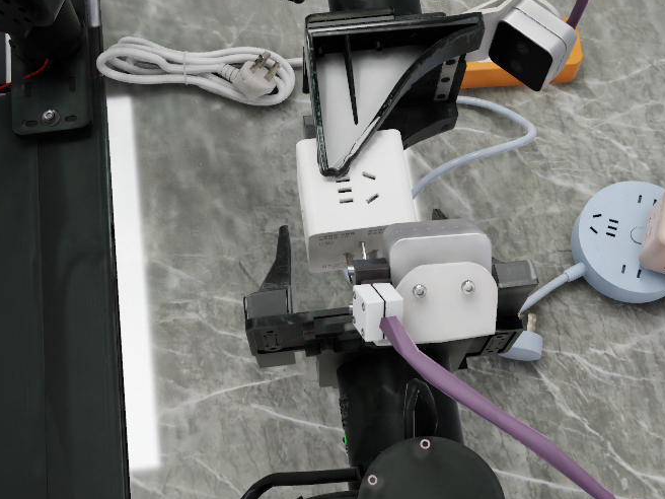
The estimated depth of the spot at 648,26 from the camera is 901 millimetres.
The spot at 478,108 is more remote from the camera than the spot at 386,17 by 344 millimetres.
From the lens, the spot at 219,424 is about 770 millimetres away.
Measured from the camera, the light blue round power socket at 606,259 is 788 millimetres away.
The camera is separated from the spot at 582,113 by 869 millimetres.
